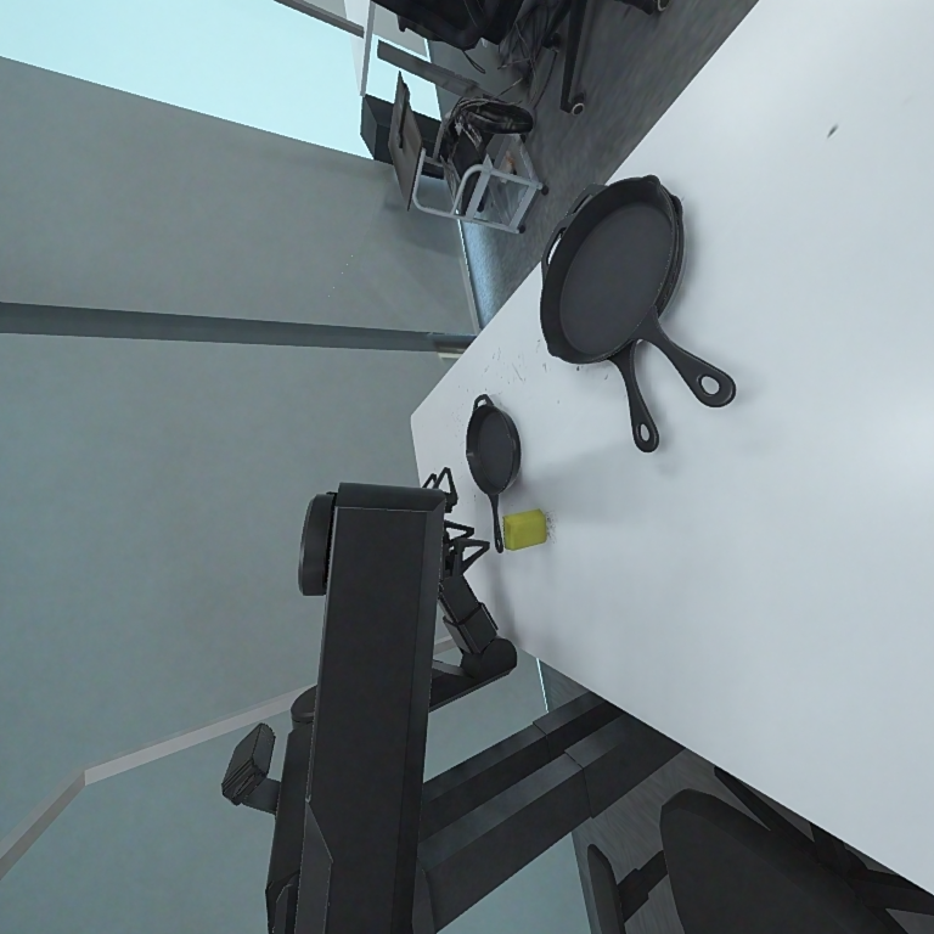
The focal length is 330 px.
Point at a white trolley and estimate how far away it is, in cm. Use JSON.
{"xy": [513, 212], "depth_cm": 183.6}
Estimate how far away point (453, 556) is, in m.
0.555
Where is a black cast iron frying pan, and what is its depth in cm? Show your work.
Position in the image: (496, 459)
Endpoints: (493, 405), (493, 541)
Apparent span = 541 - 405 = 136 px
Actual span ≈ 33.0 cm
Distance = focal length · actual span / apparent span = 330 · 33.0 / 136 = 80.1 cm
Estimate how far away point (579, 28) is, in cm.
127.1
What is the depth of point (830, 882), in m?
0.657
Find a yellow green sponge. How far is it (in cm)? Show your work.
Position in the image: (519, 534)
Endpoints: (520, 512), (527, 547)
Apparent span = √((527 - 520)² + (547 - 512)²) = 36 px
Actual span ≈ 7.1 cm
Distance = focal length · actual span / apparent span = 330 · 7.1 / 36 = 65.1 cm
